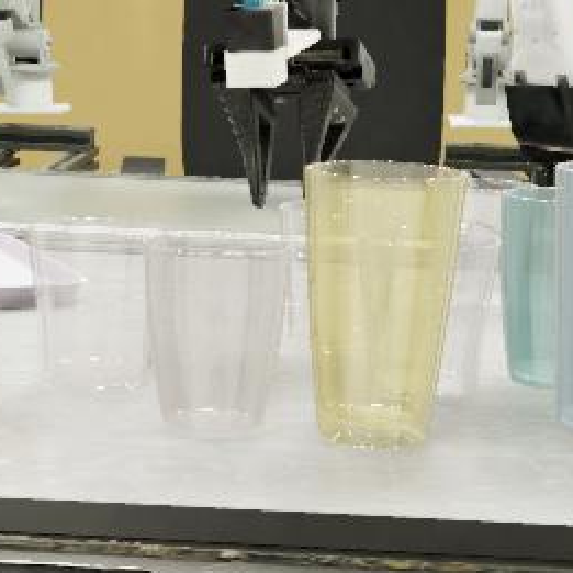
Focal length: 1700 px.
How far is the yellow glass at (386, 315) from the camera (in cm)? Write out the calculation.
Physical span: about 15.5 cm
Edges: (386, 162), (386, 447)
Span in pixels = 447 - 162 = 285 px
Distance from the camera = focal length * physical span / span in pixels = 1700 * 15.5 / 285 = 92.5 cm
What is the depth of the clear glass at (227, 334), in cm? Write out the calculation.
Physical span: about 6.8 cm
Edges: (149, 334), (281, 334)
Span in pixels = 281 - 149 = 132 px
Distance from the camera = focal length * physical span / span in pixels = 1700 * 6.8 / 132 = 87.6 cm
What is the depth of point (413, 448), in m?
0.883
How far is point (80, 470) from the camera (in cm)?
82.2
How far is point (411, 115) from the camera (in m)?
2.985
